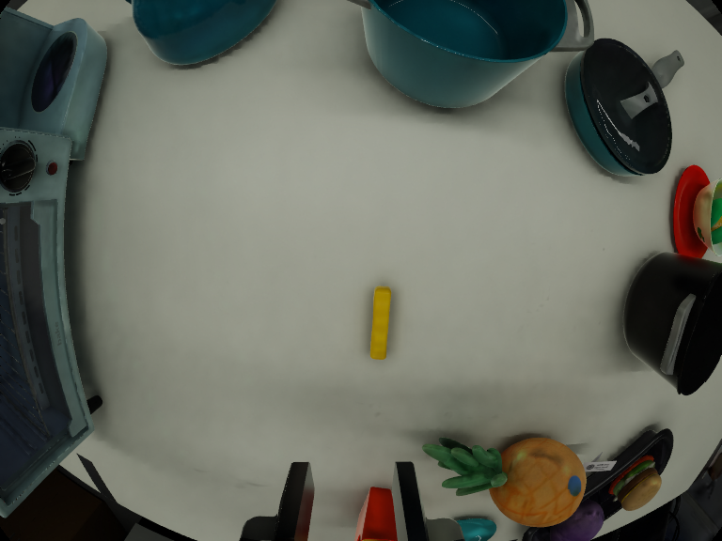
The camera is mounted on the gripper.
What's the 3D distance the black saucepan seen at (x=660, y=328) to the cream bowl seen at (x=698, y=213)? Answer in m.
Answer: 0.142 m.
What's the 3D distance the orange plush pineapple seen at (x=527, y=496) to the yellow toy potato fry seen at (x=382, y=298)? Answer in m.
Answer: 0.204 m.
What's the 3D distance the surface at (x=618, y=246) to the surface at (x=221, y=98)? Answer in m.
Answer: 0.342 m.
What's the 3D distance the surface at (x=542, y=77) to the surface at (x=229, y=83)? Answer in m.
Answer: 0.238 m.
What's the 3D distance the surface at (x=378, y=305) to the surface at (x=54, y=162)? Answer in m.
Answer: 0.292 m.
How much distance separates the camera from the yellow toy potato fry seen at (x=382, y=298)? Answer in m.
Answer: 0.198 m.
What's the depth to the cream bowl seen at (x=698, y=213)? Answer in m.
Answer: 0.161 m.
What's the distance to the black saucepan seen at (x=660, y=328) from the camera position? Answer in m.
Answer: 0.151 m.
